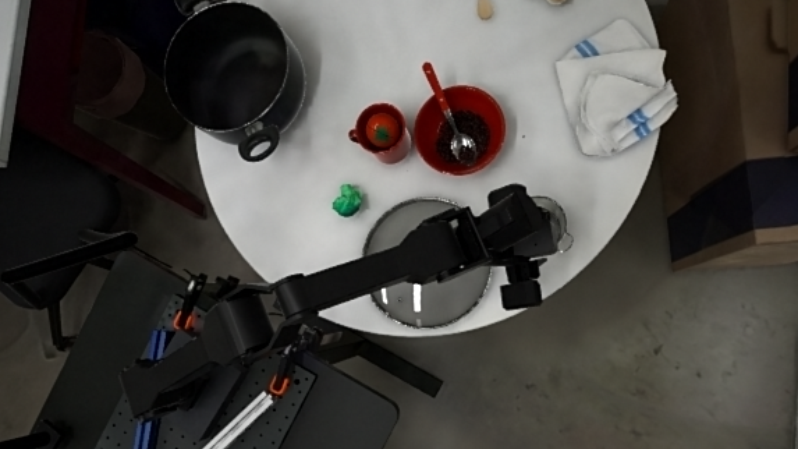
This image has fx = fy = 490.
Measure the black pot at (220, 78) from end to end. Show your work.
Actual span ≈ 26.0 cm
Opposite edges: (175, 34), (297, 112)
Span in the image = √((297 - 175)² + (112 - 34)²) = 145 px
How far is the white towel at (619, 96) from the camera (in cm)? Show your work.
Actual span ≈ 20.6 cm
Opposite edges: (584, 40), (644, 136)
Span in the image = √((644 - 584)² + (136 - 40)²) = 113 px
Depth = focal length · actual span / span in the image = 490 · 20.6 / 113 = 89.3 cm
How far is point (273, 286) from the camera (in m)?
0.551
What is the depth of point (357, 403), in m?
0.856
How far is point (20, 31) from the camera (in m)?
1.097
